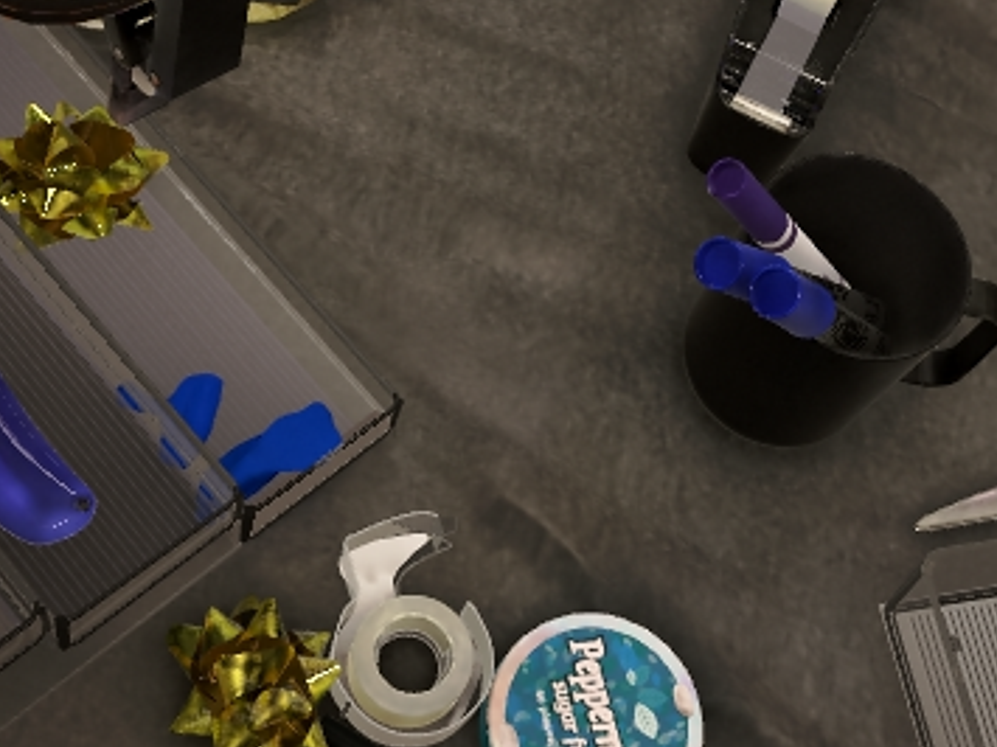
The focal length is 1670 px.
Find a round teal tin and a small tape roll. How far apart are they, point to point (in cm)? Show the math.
Round teal tin: pixel (551, 737), depth ≈ 58.4 cm
Small tape roll: pixel (459, 641), depth ≈ 59.1 cm
Gap across the image ≈ 4.6 cm
Depth gap = 59.1 - 58.4 = 0.7 cm
Distance = sqrt(gap across the image^2 + depth gap^2) = sqrt(4.6^2 + 0.7^2) = 4.7 cm
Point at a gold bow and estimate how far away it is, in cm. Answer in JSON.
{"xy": [65, 183], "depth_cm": 63.2}
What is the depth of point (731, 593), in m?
0.637
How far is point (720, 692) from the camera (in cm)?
61.5
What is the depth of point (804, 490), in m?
0.664
